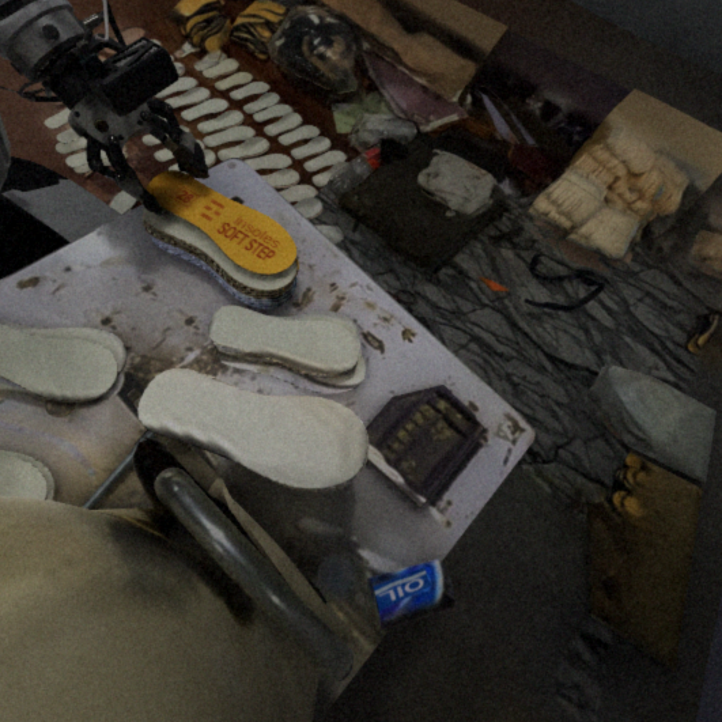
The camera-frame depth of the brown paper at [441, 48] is 5.9 feet.
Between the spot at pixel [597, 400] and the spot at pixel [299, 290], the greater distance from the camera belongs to the spot at pixel [597, 400].
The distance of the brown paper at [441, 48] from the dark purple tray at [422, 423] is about 6.2 feet.
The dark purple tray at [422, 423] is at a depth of 1.7 feet.
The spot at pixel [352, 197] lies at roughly 5.1 feet from the camera.
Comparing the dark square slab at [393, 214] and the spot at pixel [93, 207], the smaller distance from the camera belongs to the spot at pixel [93, 207].
